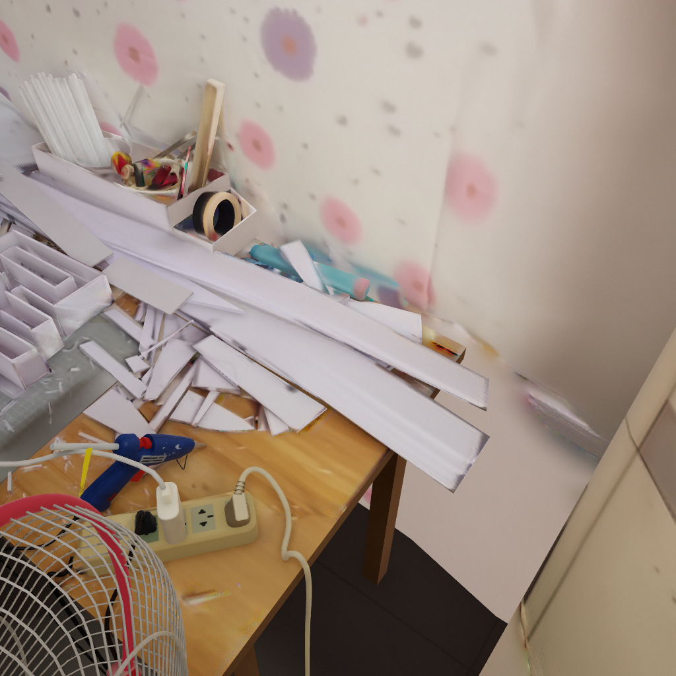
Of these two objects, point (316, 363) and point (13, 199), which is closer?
point (316, 363)

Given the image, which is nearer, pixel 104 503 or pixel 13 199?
pixel 104 503

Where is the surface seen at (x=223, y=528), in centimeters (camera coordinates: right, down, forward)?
(-12.5, 20.7, 72.6)

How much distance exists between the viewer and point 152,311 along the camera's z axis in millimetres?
987

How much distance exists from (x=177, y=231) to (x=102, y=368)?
0.263 meters

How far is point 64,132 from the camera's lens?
1128 millimetres

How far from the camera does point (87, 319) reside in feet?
3.200

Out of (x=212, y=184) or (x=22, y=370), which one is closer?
(x=22, y=370)

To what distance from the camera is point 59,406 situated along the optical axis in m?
0.871

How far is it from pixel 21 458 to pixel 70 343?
0.191m

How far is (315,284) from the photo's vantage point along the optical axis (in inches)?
39.58

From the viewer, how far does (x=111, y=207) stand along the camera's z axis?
3.616 feet

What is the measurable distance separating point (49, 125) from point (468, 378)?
811 millimetres

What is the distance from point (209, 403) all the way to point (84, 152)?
0.546 metres

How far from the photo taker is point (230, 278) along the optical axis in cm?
100.0

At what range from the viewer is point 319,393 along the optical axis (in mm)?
880

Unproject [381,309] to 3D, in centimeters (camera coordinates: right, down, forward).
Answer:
(6.5, -4.3, 99.8)
